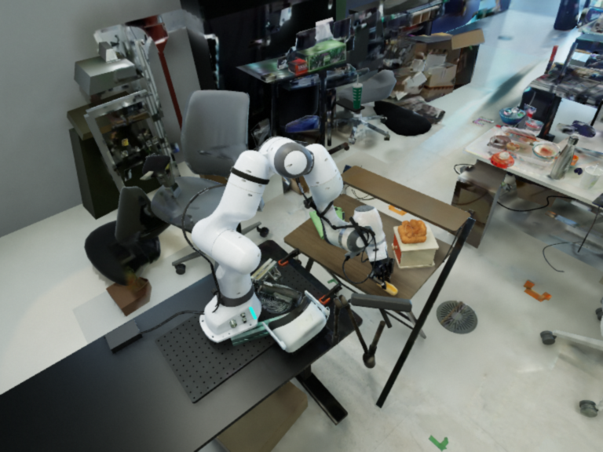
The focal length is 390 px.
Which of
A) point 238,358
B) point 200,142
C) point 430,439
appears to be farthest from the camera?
point 200,142

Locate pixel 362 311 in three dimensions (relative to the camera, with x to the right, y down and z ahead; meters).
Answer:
(0.365, 0.511, 2.325)

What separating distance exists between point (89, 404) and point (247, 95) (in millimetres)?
1665

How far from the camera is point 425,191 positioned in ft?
10.22

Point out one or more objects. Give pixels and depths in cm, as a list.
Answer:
- light grey chair [586,341]: 194.4 cm
- grey office chair [210,151]: 243.7 cm
- orange plush toy [419,227]: 155.4 cm
- white wooden box [412,252]: 156.8 cm
- white headset [302,322]: 127.0 cm

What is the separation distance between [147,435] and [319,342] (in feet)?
2.02

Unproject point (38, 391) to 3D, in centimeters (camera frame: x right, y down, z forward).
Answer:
(-88.9, 55.8, 130.8)

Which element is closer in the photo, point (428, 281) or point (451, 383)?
point (451, 383)

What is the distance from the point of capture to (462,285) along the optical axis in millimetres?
2409

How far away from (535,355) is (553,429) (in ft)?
1.22

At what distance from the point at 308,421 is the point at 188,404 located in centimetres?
83.8

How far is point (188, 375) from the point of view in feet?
4.29

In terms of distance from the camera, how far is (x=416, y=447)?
176.2cm

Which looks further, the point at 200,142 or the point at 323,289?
the point at 200,142

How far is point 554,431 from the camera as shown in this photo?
1.77 m

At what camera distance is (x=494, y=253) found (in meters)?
2.58

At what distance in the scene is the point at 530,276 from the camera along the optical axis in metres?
2.42

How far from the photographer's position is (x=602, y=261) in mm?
2461
